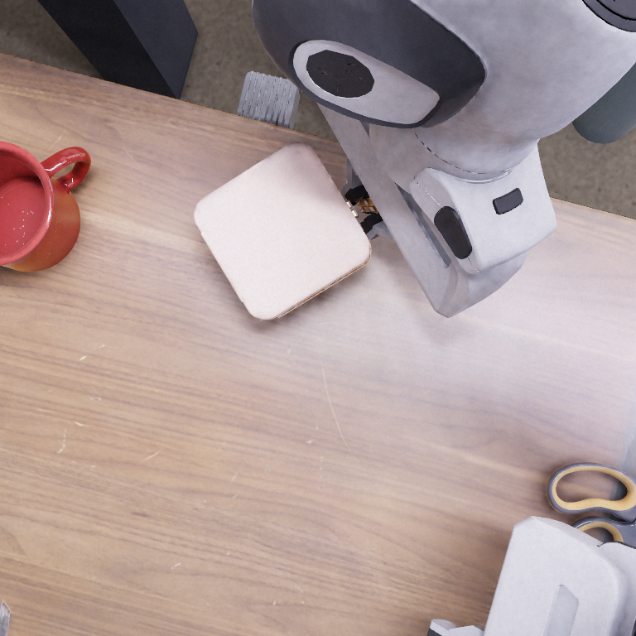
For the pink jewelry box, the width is 99 mm.
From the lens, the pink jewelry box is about 579 mm away.
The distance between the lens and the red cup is 678 mm.
